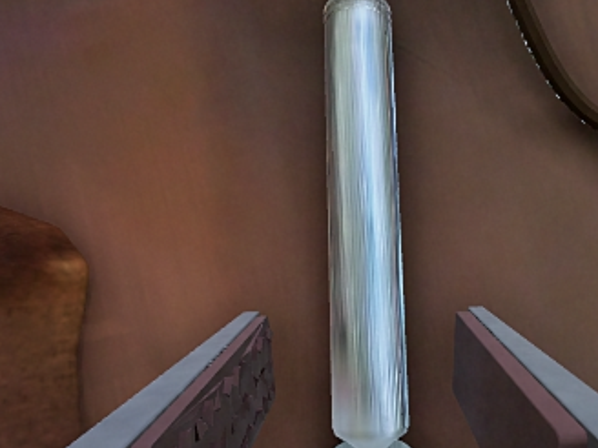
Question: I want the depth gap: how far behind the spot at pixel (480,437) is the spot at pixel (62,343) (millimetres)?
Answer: about 53 millimeters

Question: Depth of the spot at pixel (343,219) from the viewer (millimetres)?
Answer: about 104 millimeters

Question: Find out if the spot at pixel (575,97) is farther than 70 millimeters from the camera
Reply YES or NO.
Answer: YES

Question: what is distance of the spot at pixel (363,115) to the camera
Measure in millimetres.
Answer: about 111 millimeters

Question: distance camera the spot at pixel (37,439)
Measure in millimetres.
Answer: about 103 millimeters

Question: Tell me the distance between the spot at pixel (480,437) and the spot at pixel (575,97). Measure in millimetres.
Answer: about 94 millimeters

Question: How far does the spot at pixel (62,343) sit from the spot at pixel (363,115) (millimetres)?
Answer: about 91 millimeters

